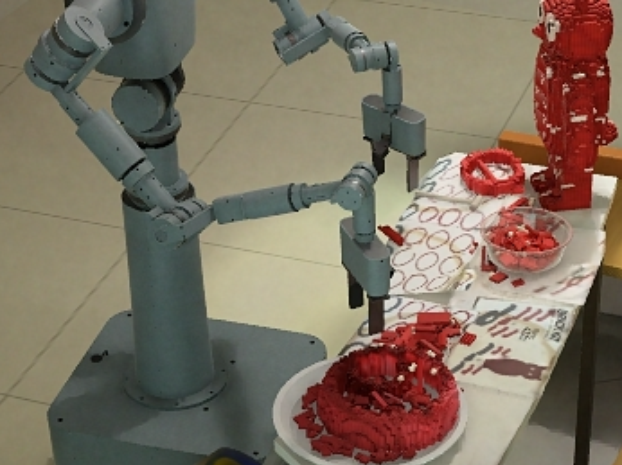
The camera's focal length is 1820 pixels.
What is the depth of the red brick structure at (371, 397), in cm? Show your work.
Real size ~ 25.7 cm
Opposite edges: (318, 397), (457, 397)
Size in the image = 457 - 318 = 139 px
Depth = focal length * real size / size in the image = 1820 * 25.7 / 139 = 336.5 cm
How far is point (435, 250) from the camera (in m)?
3.852
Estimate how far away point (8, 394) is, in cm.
483.9
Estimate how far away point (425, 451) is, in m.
3.305
